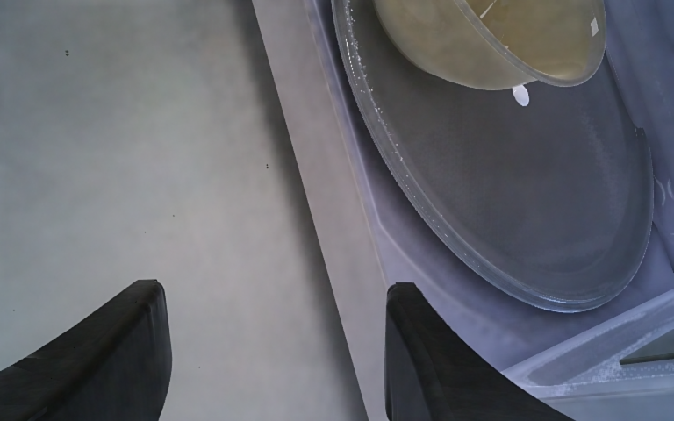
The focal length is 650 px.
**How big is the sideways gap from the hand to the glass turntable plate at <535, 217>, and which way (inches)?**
right 4.4 inches

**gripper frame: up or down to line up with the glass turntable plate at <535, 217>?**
down

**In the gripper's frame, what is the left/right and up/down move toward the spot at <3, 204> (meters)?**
left 0.103 meters and down 0.015 meters

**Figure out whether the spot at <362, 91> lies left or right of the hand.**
right

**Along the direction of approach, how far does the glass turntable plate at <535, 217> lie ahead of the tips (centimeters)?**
18.8 centimeters

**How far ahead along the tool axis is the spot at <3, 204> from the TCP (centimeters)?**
9.6 centimeters

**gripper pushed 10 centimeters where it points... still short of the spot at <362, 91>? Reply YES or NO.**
YES

